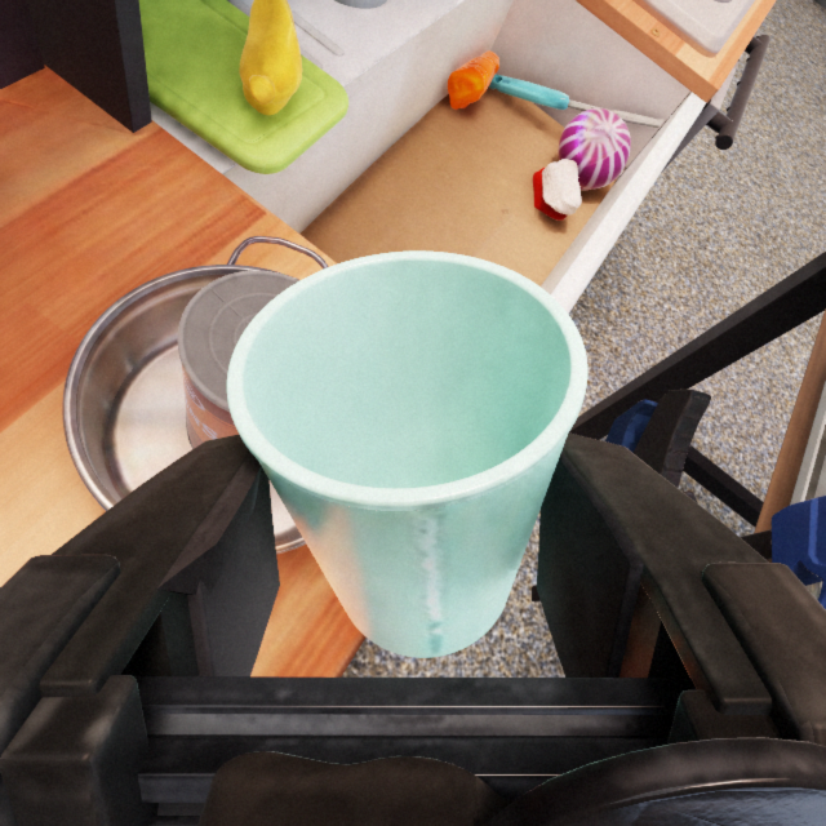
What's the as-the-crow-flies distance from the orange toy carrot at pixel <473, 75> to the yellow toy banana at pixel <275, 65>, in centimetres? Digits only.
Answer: 22.8
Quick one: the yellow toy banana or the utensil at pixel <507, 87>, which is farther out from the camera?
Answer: utensil
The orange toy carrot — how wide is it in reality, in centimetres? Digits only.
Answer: 2.5
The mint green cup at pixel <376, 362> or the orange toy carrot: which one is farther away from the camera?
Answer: orange toy carrot
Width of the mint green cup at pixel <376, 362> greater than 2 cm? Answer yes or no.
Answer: yes
